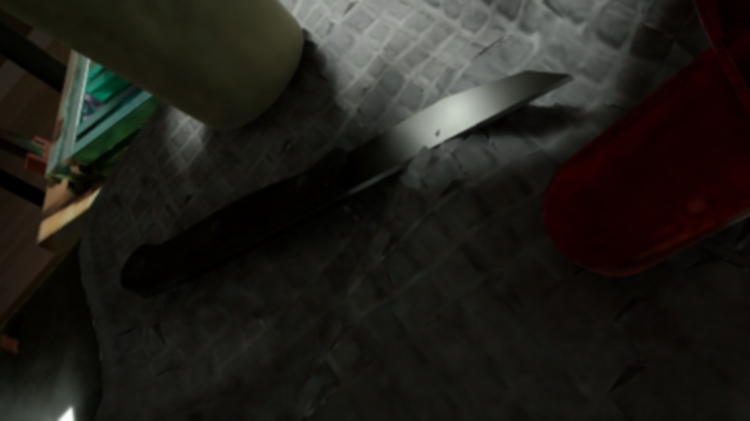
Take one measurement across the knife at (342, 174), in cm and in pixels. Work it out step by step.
Real size: about 1.7 cm
Opposite edges: (331, 150), (354, 197)
Apparent size = sqrt((354 - 331)^2 + (197 - 150)^2) = 52 px
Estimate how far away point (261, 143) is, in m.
0.297
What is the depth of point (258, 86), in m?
0.287
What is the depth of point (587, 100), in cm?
20.5
